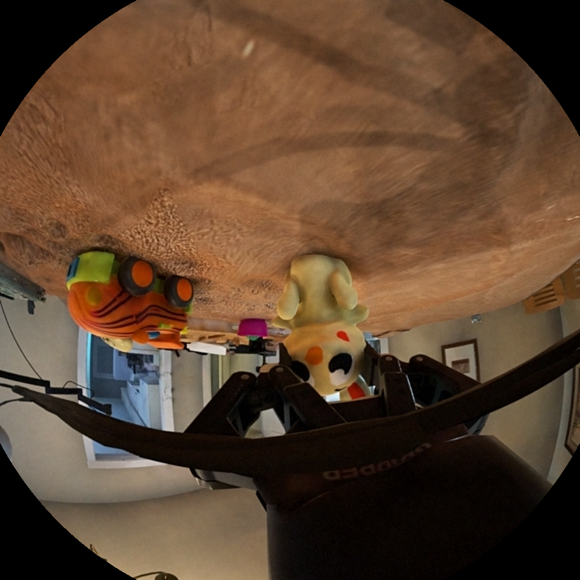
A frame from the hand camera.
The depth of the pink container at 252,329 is 38.8 centimetres.
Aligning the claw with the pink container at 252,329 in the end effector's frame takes 7.5 centimetres to the left and 6.2 centimetres down.
